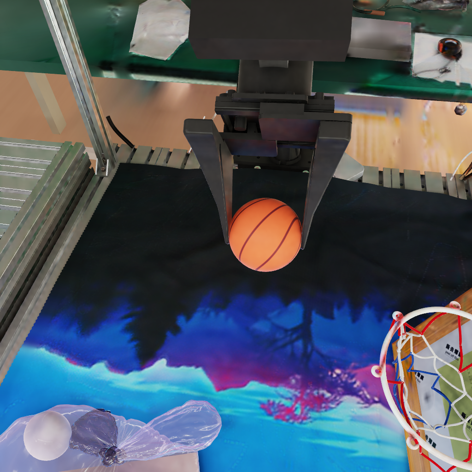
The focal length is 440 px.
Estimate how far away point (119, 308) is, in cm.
71.7
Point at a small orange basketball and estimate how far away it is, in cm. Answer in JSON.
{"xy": [255, 230], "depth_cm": 34.8}
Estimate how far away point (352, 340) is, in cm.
66.2
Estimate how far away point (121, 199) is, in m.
0.87
